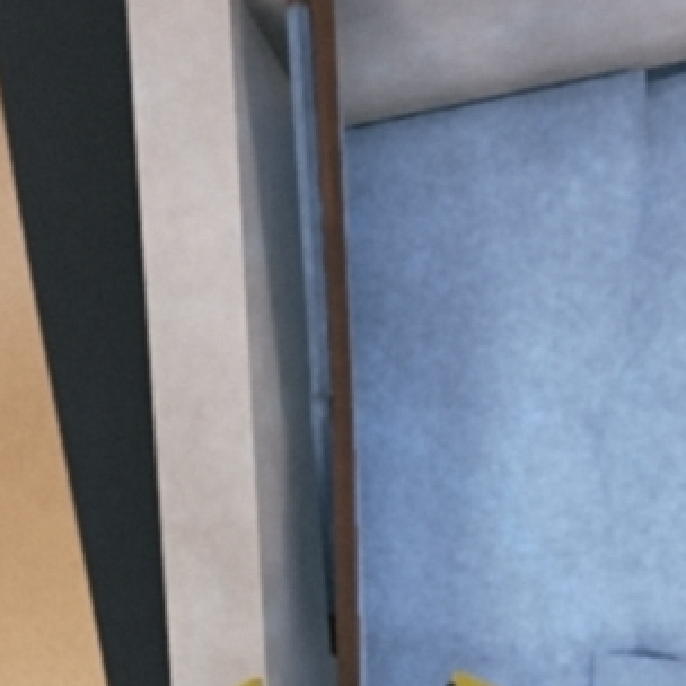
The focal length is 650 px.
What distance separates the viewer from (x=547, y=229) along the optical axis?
0.180m

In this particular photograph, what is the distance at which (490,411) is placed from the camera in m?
0.178

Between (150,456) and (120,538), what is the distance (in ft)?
0.102

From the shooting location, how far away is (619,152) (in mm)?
178

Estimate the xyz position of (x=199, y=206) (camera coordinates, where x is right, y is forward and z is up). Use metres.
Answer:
(-0.029, 0.139, 0.026)

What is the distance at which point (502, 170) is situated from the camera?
0.186m

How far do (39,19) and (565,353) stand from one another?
0.677ft

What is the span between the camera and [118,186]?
0.754ft

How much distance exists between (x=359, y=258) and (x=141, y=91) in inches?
2.85

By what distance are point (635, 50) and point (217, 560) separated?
0.158 meters

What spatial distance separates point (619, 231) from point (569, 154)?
0.077 ft

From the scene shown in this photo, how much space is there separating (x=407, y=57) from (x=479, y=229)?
4.4 cm

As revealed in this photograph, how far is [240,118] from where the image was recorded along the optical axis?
142 mm

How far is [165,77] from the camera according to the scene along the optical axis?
0.144m

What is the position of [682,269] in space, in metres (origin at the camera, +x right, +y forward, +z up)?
(0.082, 0.169, 0.016)

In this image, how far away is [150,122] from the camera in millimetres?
144

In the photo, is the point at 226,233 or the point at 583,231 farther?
the point at 583,231

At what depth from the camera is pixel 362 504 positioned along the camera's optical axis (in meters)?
0.184

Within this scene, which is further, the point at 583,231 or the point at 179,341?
the point at 583,231

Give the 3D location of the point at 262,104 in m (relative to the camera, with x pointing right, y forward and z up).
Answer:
(-0.018, 0.158, 0.050)
